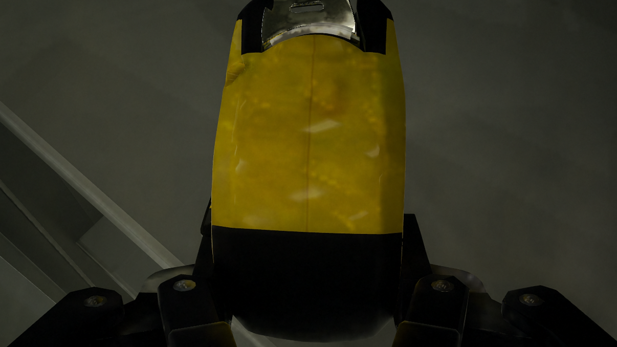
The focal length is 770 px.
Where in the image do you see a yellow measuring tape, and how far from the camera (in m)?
(292, 207), 0.170 m

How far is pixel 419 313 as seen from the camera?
0.523ft

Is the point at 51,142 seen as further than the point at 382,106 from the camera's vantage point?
Yes

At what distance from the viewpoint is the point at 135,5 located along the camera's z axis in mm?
330

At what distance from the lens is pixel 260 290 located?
18.0cm

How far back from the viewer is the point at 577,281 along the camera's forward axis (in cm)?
28.2

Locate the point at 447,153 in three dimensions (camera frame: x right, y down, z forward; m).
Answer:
(0.055, -0.008, 0.302)

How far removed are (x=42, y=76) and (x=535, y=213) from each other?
0.670ft

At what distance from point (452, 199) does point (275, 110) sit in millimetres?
137

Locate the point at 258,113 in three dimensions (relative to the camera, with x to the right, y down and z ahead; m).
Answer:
(-0.011, -0.014, 0.175)

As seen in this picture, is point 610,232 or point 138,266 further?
point 138,266

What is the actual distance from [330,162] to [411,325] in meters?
0.041

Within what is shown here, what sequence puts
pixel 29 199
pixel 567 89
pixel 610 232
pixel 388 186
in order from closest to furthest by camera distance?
1. pixel 388 186
2. pixel 610 232
3. pixel 567 89
4. pixel 29 199

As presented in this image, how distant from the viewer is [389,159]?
6.77 inches

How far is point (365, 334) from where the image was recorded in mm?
197

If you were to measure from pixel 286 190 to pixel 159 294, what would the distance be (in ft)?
0.117

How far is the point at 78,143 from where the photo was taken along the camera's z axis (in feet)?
0.994

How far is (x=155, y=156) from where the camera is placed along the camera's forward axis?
0.987 feet
